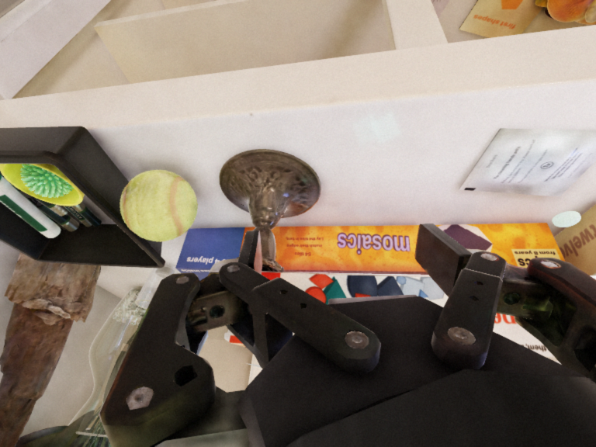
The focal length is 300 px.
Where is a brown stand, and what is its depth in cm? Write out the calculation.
Location: (271, 196)
Endpoints: (250, 217), (320, 182)
Span in the image = sqrt((320 - 250)^2 + (217 - 182)^2) = 78 px
Real span ≈ 6.9 cm
Distance from the camera = focal length * real span / span in the image = 300 * 6.9 / 78 = 26.5 cm
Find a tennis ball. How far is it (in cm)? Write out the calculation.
Location: (159, 214)
Endpoints: (134, 233), (182, 177)
Span in the image = sqrt((182 - 134)^2 + (233 - 177)^2) = 74 px
Real span ≈ 6.1 cm
Distance from the camera = focal length * real span / span in the image = 300 * 6.1 / 74 = 24.7 cm
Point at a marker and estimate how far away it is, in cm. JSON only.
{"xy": [10, 198], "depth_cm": 29.1}
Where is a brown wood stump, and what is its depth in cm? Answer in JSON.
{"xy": [32, 328], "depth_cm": 39.2}
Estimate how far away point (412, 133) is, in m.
0.21
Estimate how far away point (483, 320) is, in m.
0.08
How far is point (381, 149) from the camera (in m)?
0.23
